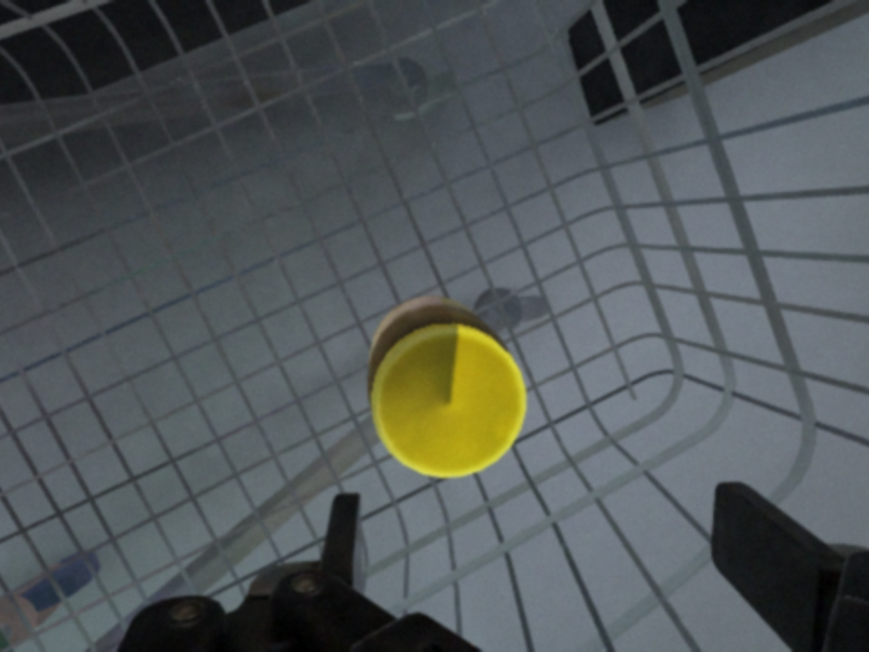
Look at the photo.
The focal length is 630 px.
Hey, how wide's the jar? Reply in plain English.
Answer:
The width across the jar works out to 0.061 m.
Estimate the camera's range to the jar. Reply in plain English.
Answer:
The camera is separated from the jar by 0.256 m.
